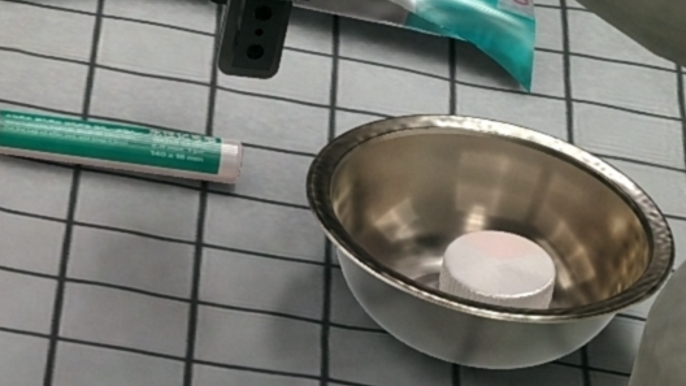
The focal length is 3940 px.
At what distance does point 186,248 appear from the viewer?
1439mm

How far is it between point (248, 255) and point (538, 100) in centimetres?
18.9

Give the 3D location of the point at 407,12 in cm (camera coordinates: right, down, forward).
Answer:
(2.6, -7.2, 158.2)

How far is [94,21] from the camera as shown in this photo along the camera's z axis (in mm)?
1564

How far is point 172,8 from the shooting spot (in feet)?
5.205

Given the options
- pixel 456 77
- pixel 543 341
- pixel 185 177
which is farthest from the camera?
pixel 456 77

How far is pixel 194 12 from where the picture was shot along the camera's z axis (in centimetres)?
158.7

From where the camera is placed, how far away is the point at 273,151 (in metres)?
1.510

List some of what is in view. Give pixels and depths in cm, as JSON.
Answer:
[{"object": "silver metal bowl", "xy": [374, 205], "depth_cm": 145.2}, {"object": "green marker", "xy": [107, 141], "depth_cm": 146.6}]

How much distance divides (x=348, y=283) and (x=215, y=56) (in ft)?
0.601

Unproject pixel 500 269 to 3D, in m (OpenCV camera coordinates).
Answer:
(0.057, 0.028, 1.432)

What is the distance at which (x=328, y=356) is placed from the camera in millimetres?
1395

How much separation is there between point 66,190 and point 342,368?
137 mm

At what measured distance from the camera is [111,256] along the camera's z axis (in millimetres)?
1424

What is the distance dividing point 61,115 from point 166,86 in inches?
2.04

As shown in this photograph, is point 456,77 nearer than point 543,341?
No

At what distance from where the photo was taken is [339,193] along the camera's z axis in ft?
4.687

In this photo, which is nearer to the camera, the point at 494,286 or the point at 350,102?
the point at 494,286
